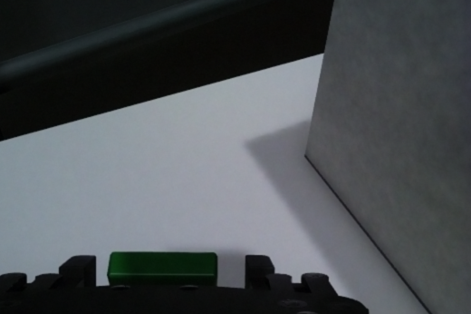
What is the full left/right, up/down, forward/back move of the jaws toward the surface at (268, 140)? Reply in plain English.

1.9 inches to the right, 1.9 inches up and 5.7 inches forward in the gripper frame.

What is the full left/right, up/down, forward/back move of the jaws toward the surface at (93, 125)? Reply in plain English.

2.2 inches to the left, 2.3 inches up and 6.1 inches forward in the gripper frame.

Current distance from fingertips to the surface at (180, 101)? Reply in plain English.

7.3 inches.

